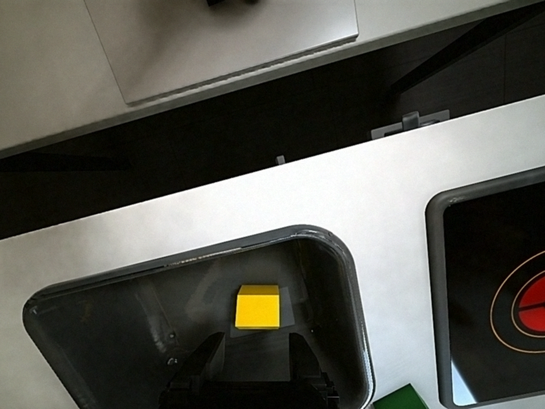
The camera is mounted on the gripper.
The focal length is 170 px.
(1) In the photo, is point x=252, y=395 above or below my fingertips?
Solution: below
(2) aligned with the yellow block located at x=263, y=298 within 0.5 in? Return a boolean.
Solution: false
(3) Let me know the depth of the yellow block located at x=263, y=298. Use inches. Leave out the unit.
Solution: 6
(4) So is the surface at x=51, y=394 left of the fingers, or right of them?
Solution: left
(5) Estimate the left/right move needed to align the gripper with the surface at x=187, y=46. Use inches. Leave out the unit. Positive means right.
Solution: -3
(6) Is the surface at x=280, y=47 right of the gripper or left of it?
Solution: right
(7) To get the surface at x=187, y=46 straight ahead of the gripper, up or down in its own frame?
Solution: up
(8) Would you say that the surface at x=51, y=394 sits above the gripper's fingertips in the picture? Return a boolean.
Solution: false
